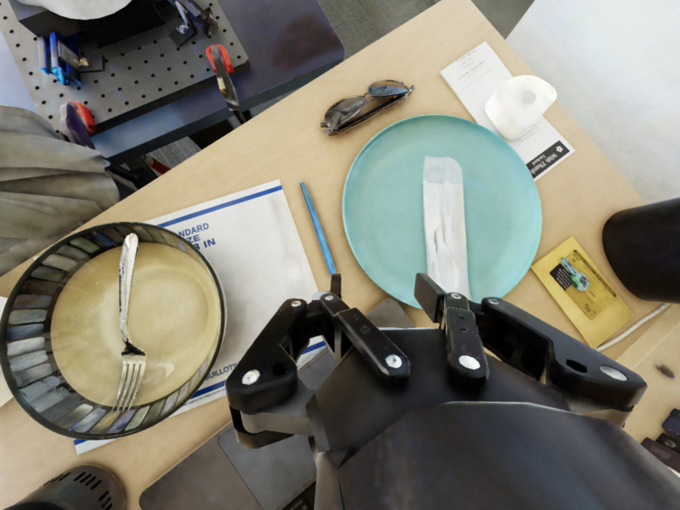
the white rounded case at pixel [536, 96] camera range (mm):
279
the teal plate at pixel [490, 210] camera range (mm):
283
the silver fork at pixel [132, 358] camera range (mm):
211
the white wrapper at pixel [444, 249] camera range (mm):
259
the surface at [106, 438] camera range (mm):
177
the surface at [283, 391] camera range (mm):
68
